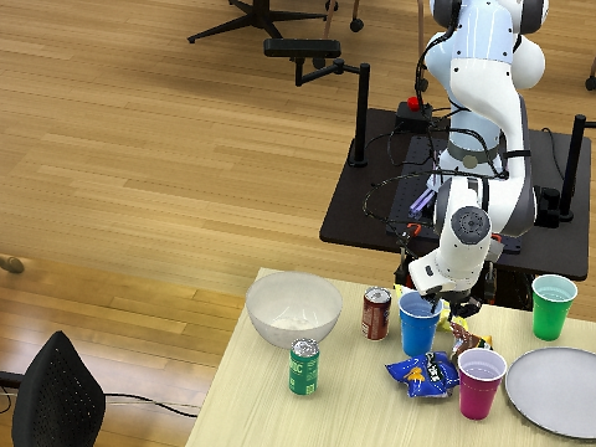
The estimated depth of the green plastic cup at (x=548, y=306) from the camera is 242 cm.
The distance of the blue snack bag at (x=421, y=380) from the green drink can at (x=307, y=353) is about 23 cm.
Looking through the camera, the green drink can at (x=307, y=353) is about 226 cm away.
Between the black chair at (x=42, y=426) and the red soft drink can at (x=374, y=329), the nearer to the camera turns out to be the black chair.
